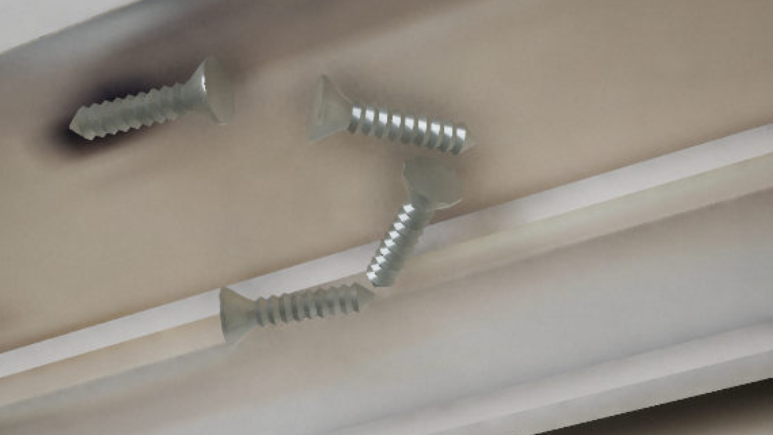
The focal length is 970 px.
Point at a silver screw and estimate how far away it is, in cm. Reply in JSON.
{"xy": [235, 305], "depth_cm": 11.9}
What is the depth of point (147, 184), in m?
0.12
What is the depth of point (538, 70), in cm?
10.9
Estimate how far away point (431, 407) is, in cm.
13.8
